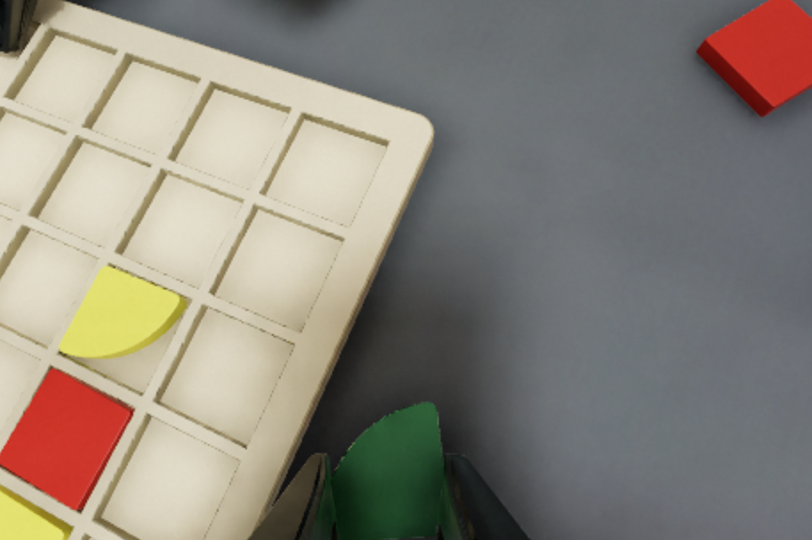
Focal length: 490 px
Q: Tool tip moves 3.2 centimeters along its heading. Still short of the red square tile located at 777,71 afterwards?
A: yes
Q: To center the gripper on the red square tile located at 777,71, go left or right?
A: right
Q: Should the gripper go up or down in the onboard camera view so it's aimed squarely at the red square tile located at 777,71?
A: up
